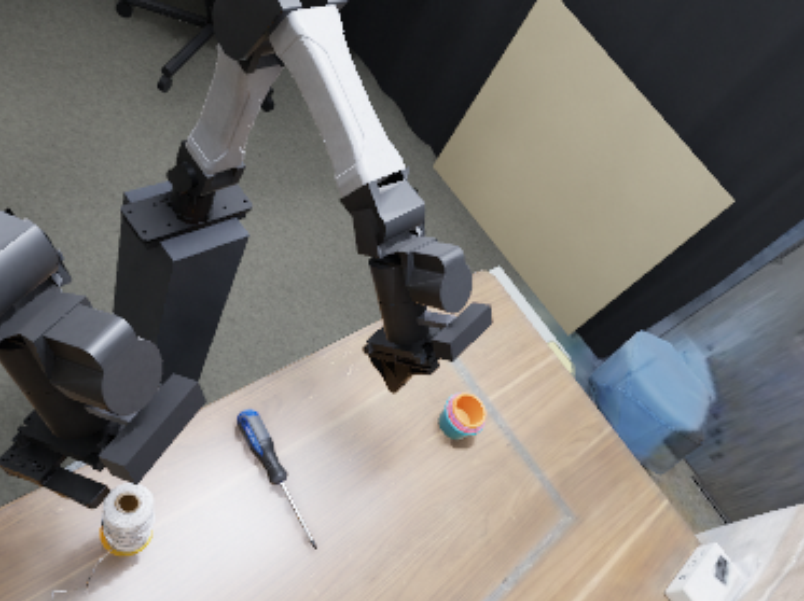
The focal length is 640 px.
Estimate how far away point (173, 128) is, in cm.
221.2
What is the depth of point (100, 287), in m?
1.841
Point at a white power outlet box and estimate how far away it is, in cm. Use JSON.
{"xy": [705, 595], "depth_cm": 107.3}
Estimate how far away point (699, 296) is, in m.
2.222
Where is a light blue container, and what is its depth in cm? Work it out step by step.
Pixel: (647, 390)
Opposite edges: (616, 353), (692, 452)
Size in pixels = √((692 - 616)² + (452 - 353)²) = 125 px
Actual size ≈ 42.7 cm
Distance from the camera = focal length · actual size / size in pixels = 640 · 42.7 / 125 = 218.6 cm
